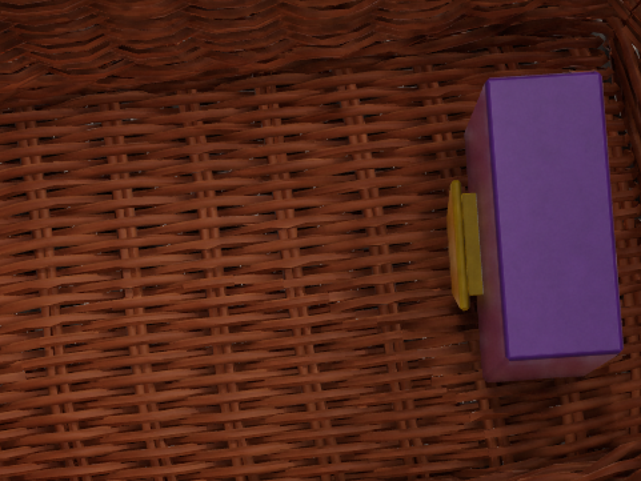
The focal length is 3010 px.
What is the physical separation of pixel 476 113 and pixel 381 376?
8.9cm

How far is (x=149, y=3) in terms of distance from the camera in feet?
2.676

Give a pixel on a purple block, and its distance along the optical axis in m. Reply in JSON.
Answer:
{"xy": [519, 156], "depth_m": 0.755}

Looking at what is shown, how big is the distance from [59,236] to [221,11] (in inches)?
3.21

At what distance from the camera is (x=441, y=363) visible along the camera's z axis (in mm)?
840

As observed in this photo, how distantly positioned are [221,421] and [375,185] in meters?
0.079

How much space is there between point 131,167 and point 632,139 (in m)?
0.142

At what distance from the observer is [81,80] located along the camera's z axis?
85.3cm

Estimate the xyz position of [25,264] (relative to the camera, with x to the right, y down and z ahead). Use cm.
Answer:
(-8.3, 0.7, 84.9)

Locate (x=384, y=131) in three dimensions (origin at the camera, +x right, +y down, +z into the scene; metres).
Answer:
(0.018, -0.031, 0.851)

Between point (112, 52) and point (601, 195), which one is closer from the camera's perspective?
point (601, 195)

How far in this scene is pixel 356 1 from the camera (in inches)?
32.38

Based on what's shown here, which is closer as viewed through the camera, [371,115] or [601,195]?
[601,195]

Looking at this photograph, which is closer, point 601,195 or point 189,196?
point 601,195

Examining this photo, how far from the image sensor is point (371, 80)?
0.855 metres

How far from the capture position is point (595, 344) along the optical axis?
0.750 metres

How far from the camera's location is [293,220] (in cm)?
84.6

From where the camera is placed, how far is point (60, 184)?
0.853 m
